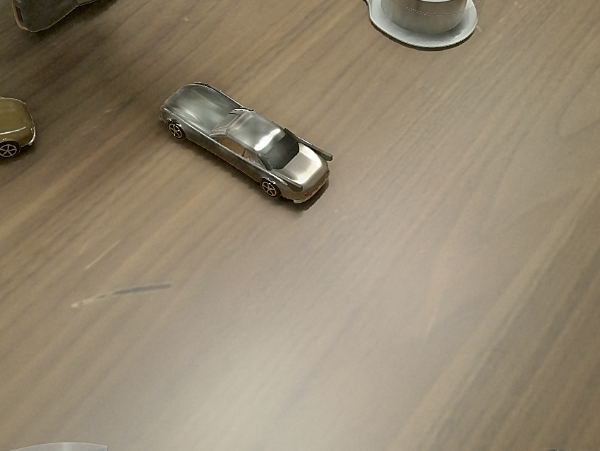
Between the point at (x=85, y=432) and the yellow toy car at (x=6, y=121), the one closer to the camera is the point at (x=85, y=432).
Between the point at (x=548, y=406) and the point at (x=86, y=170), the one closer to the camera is the point at (x=548, y=406).
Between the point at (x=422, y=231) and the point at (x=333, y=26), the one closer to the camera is the point at (x=422, y=231).
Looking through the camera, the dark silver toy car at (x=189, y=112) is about 39.1 cm away.
